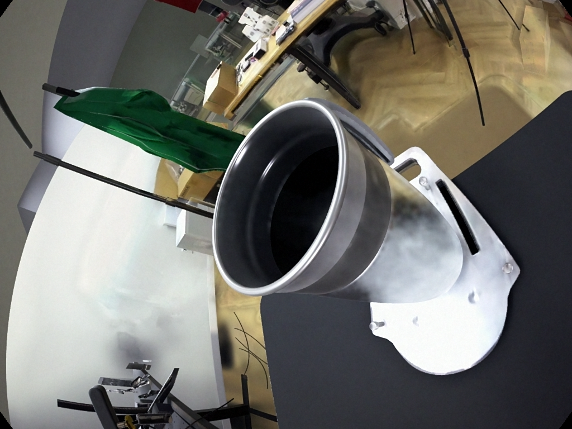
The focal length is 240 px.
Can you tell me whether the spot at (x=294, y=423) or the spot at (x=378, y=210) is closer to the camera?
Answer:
Going with the spot at (x=378, y=210).
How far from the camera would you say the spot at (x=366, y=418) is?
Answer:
It's roughly 233 mm from the lens.
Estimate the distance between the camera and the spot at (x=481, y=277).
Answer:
Roughly 182 mm from the viewpoint.
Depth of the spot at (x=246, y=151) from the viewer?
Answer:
124 mm, roughly.
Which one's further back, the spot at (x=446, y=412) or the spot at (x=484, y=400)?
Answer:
the spot at (x=446, y=412)
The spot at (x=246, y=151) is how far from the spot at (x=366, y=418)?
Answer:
Around 358 mm.
